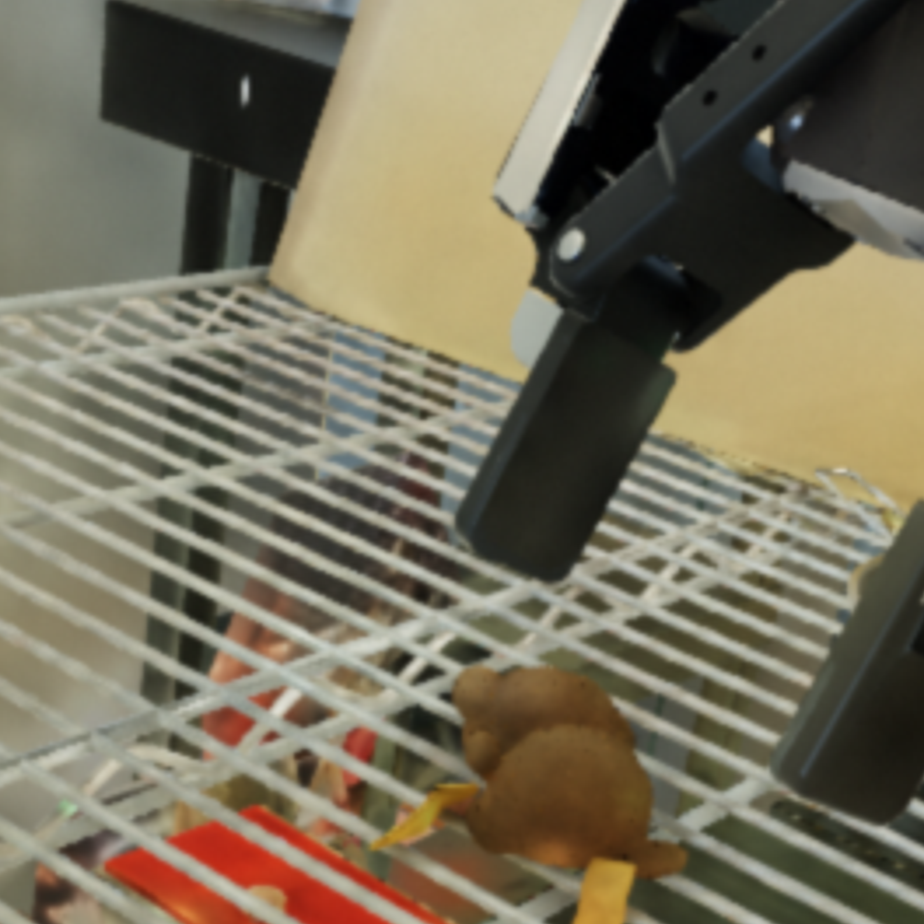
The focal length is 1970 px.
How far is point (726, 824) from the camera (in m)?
1.266
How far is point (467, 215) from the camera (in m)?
0.770
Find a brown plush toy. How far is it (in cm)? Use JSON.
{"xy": [589, 761], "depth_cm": 43.4}
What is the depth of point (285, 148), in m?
1.033
